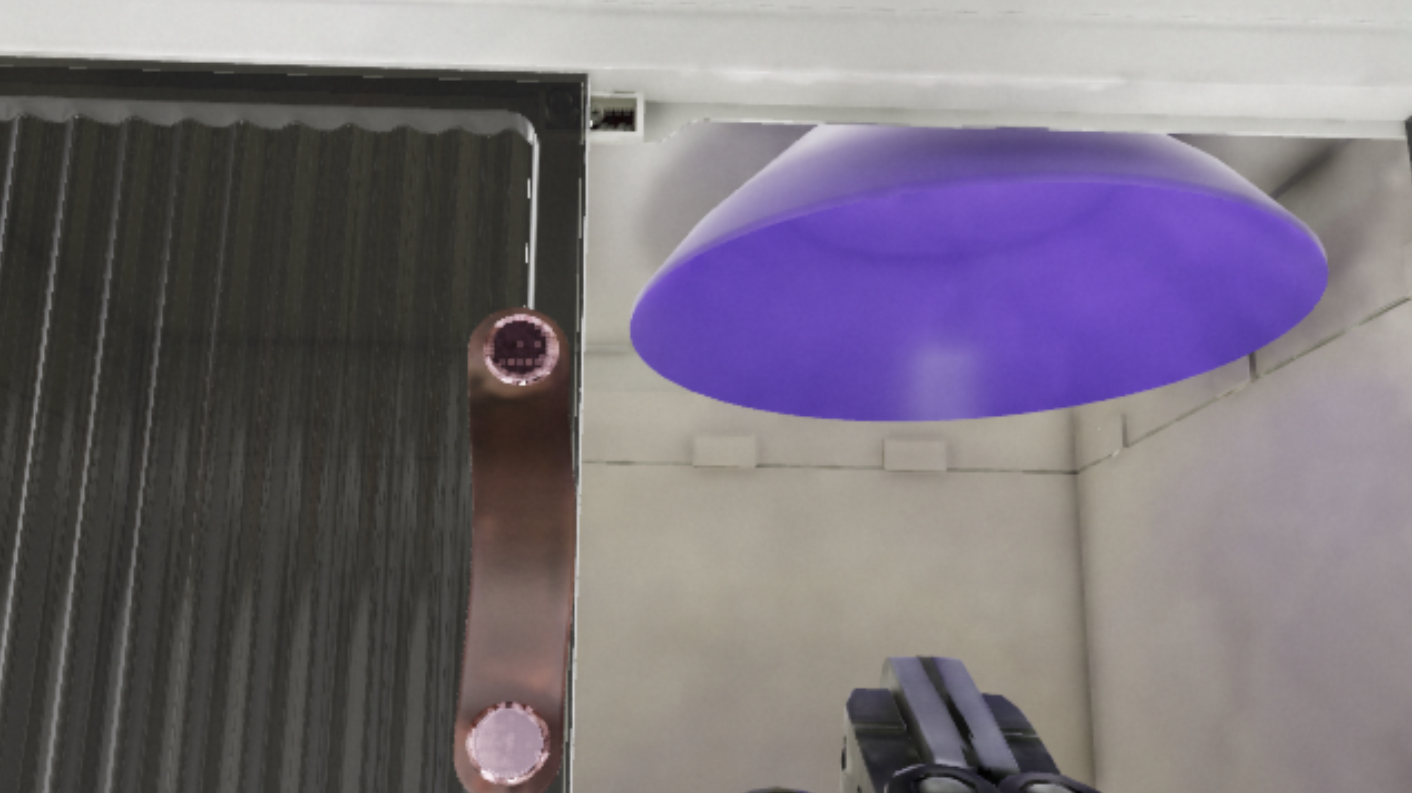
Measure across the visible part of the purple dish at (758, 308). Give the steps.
True size ≈ 18.7 cm
Edge pixels: (654, 272), (1326, 272)
Apparent size = 1326 - 654 = 672 px
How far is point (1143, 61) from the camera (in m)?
0.231
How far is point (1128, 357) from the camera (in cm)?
38.3
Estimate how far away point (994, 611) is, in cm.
49.5
